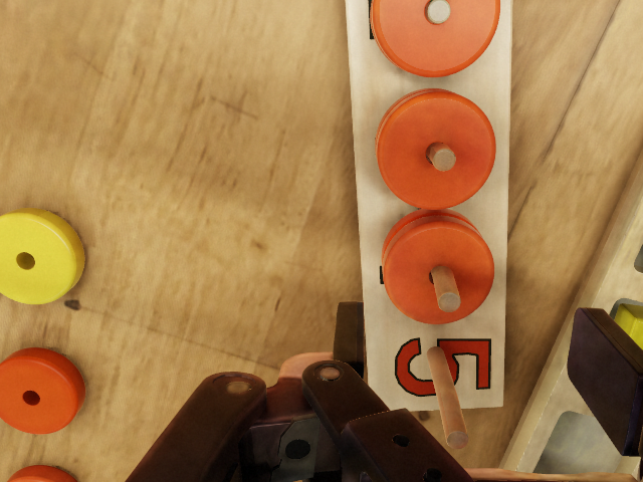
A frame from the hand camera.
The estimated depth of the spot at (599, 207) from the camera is eight inches.
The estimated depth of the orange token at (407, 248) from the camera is seven inches.
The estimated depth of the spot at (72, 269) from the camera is nine inches.
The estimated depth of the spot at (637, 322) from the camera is eight inches.
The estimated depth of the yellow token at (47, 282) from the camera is nine inches.
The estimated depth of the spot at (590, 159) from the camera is eight inches.
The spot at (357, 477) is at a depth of four inches.
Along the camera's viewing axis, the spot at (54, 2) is eight inches out.
